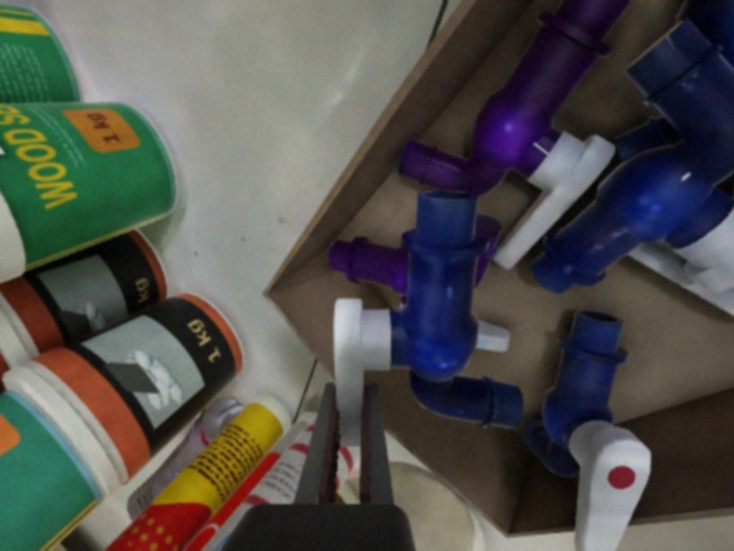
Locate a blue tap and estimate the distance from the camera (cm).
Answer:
[408, 340], 12.5 cm

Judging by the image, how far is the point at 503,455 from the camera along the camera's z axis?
0.711 feet

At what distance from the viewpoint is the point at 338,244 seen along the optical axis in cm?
21.2

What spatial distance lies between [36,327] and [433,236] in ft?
0.986

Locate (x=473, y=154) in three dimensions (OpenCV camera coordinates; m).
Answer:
(0.044, -0.050, 0.154)

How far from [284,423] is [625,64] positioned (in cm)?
34.8

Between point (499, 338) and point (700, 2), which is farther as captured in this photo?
point (499, 338)

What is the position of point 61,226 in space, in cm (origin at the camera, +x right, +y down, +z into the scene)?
(-18.5, -3.0, 22.6)

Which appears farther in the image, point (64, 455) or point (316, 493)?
point (64, 455)

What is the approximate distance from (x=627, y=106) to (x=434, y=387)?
0.126 metres

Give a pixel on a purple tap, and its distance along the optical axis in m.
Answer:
[523, 106], 0.133 m

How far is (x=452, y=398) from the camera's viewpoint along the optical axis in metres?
0.136

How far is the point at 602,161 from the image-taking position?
0.438 ft

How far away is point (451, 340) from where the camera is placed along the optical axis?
0.120 meters

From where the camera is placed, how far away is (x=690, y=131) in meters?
0.105

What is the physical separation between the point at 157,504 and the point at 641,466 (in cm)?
30.0

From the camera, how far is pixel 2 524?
0.660 feet

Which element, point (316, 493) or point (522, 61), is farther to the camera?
point (522, 61)

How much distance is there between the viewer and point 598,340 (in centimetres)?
16.1
